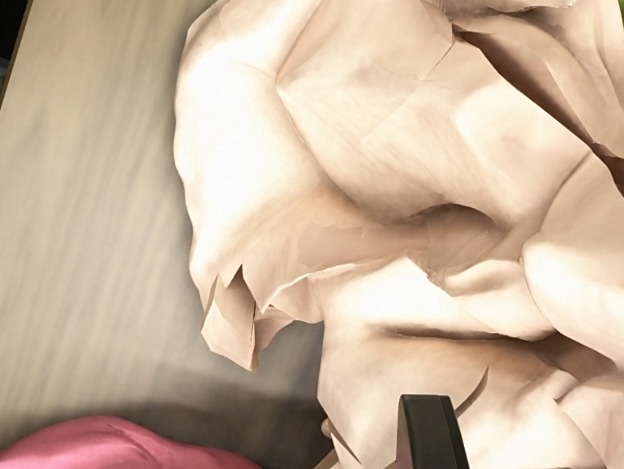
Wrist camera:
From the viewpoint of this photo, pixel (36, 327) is 37.4cm away.
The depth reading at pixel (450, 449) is 14.3cm.
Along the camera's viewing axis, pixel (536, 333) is 28.3cm out.
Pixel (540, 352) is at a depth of 29.5cm.
